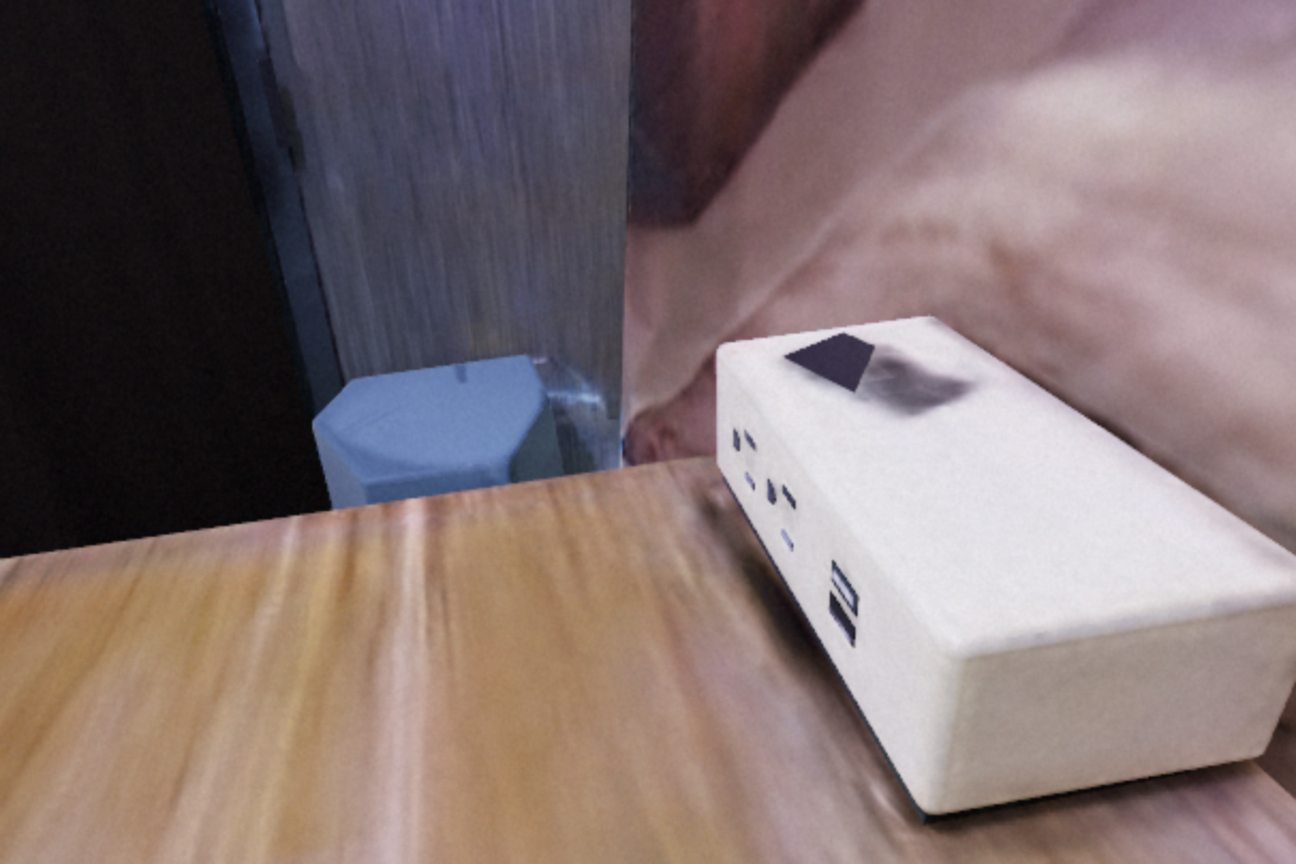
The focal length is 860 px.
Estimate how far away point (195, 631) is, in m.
0.236
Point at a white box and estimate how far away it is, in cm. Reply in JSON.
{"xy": [959, 595], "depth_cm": 15.1}
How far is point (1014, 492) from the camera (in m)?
0.177
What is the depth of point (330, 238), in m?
1.465
